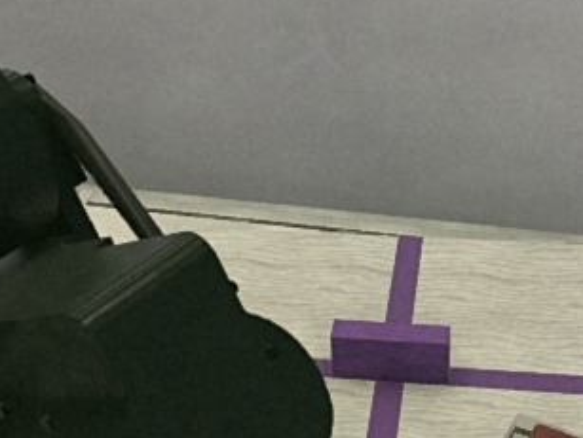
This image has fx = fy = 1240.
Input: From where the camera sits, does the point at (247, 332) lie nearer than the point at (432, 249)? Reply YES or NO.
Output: YES
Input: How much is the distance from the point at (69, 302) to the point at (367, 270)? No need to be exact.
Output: Straight line: 44 cm.
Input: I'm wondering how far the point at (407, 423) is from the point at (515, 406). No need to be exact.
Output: It comes to 5 cm.
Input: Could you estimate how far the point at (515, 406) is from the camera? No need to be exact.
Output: Roughly 58 cm.
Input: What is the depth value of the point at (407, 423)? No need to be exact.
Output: It's about 58 cm away.
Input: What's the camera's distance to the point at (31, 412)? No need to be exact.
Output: Estimated at 27 cm.
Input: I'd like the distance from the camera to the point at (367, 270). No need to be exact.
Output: The depth is 68 cm.
